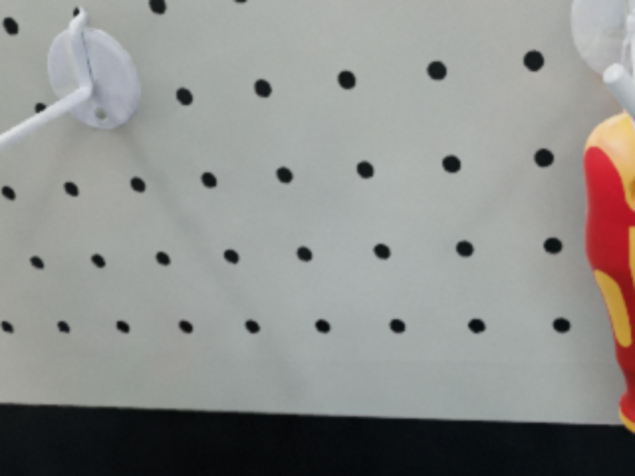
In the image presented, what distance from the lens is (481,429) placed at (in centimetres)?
40.1

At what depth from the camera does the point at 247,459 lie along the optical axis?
1.580 ft

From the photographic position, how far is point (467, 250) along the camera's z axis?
0.360 m

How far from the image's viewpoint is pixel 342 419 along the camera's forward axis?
1.435 ft

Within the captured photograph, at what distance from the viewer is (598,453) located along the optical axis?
1.236ft

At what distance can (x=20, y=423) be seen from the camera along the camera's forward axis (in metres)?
0.547

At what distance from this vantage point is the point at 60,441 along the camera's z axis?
54.1 centimetres
